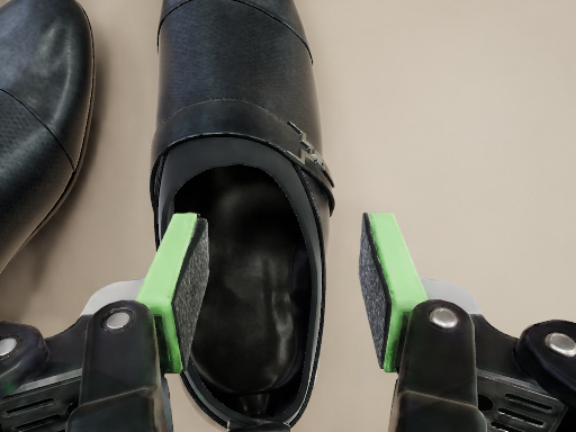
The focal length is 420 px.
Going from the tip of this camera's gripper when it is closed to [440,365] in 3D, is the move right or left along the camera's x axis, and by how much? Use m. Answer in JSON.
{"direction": "right", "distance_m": 0.026}

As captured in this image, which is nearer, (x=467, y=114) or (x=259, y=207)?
(x=259, y=207)

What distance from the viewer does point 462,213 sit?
27.5 cm

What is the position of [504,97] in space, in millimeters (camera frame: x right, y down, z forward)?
(144, -79, 283)

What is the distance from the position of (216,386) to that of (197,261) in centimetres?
12.4

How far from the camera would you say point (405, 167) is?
0.273m

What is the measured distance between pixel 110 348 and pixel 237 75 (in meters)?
0.149

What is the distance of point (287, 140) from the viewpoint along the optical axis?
0.598 feet

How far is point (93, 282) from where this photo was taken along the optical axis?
0.250 meters

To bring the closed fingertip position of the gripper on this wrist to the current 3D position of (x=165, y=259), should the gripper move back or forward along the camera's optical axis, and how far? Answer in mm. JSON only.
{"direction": "back", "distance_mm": 27}

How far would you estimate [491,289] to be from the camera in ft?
0.901

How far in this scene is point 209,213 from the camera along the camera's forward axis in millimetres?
229

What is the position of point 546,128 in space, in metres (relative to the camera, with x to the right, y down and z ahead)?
(0.173, -0.058, 0.284)

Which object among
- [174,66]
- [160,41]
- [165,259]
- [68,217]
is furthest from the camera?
[68,217]

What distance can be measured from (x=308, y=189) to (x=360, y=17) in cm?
15.4

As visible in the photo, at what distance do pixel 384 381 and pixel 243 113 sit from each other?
0.188 meters

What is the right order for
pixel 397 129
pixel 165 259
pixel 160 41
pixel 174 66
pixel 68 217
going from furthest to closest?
pixel 397 129 → pixel 68 217 → pixel 160 41 → pixel 174 66 → pixel 165 259

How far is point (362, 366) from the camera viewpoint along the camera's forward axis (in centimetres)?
26.3

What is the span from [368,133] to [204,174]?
109 millimetres

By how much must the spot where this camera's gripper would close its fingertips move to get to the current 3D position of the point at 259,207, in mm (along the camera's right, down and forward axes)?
(-15, -11, 108)

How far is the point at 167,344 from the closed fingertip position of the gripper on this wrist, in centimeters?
4.7

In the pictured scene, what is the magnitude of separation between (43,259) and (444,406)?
0.821ft

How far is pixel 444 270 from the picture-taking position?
27.2 centimetres

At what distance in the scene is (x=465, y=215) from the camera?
27.5 cm

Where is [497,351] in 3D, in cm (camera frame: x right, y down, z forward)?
(3.9, 2.5, 8.0)

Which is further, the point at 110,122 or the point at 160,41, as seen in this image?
the point at 110,122

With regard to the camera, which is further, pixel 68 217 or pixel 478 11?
pixel 478 11
